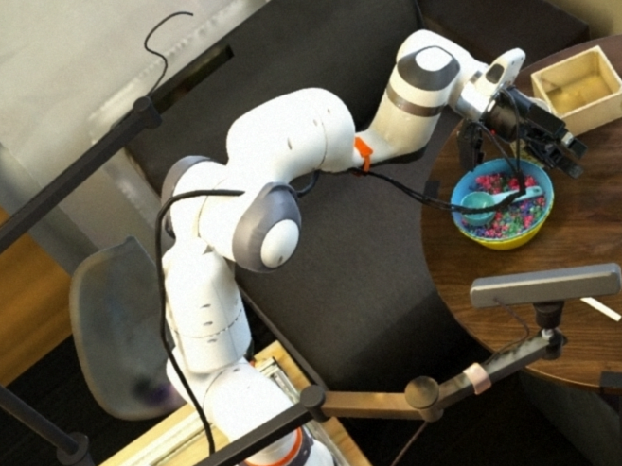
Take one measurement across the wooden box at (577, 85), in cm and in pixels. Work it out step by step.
Physical size ≈ 14.4 cm
Edges: (566, 58), (595, 127)
Apparent size = √((595 − 566)² + (127 − 58)²) = 75 px
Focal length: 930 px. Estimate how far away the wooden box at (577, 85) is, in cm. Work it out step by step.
Distance = focal length × physical size ÷ apparent size = 930 × 14.4 ÷ 75 = 178.6 cm
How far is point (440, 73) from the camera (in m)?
1.394
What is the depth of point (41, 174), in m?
2.853
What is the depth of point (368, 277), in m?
2.479
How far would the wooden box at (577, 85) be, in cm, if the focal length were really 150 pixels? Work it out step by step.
Distance = focal length × physical size ÷ apparent size = 150 × 14.4 ÷ 75 = 28.8 cm
